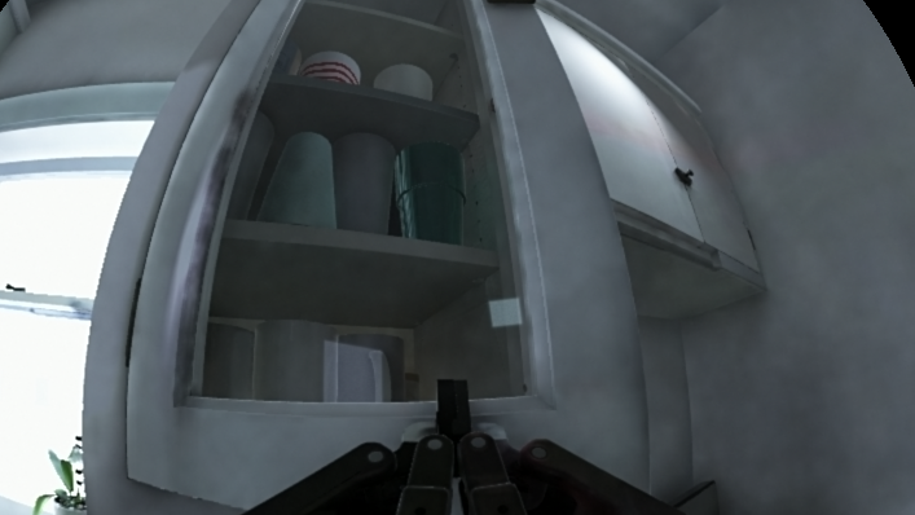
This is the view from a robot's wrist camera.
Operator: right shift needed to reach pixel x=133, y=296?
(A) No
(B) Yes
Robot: (A) No
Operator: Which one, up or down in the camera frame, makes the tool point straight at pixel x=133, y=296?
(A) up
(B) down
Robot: (A) up
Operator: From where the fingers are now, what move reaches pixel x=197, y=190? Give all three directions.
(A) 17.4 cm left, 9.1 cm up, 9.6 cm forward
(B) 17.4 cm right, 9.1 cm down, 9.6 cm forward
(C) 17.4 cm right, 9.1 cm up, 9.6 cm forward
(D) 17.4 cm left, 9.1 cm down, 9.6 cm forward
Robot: (A) 17.4 cm left, 9.1 cm up, 9.6 cm forward
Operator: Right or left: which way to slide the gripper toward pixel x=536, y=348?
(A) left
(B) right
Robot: (B) right
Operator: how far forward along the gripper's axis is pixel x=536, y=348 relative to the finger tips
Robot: 1.8 cm.
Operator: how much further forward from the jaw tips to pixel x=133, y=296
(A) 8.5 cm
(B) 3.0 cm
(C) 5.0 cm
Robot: (C) 5.0 cm
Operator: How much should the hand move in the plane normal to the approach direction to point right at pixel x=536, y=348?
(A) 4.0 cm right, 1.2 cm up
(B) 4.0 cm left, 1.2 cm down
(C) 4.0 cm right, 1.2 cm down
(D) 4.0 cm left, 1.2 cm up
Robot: (A) 4.0 cm right, 1.2 cm up
